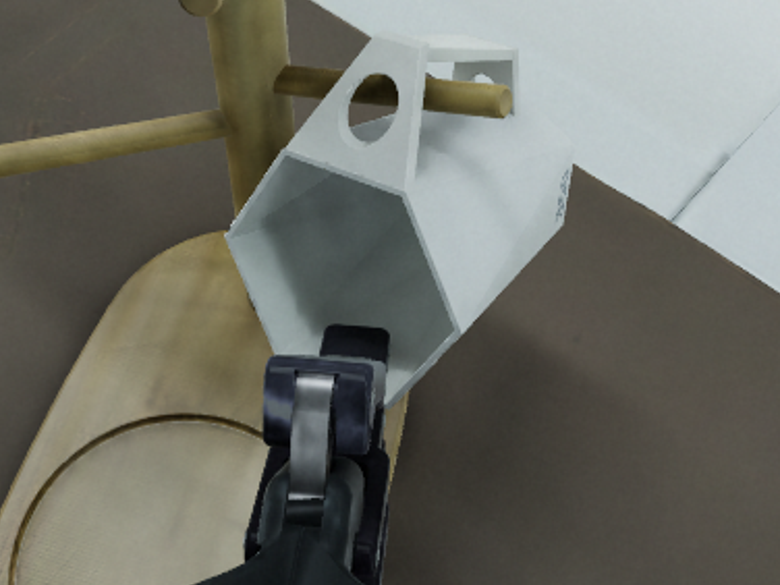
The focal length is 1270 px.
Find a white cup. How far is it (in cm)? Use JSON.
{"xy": [397, 237], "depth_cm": 46.0}
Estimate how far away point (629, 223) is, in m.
0.559
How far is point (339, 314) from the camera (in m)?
0.432
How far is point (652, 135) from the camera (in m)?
0.593
